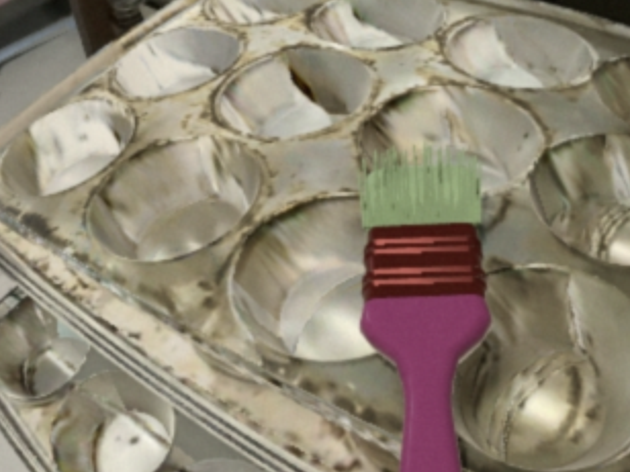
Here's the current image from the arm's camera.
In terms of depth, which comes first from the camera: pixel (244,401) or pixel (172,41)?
Pixel (244,401)
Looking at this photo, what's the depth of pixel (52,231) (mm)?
~252 mm
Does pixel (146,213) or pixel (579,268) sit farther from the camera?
Pixel (146,213)
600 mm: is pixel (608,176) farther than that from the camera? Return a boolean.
False
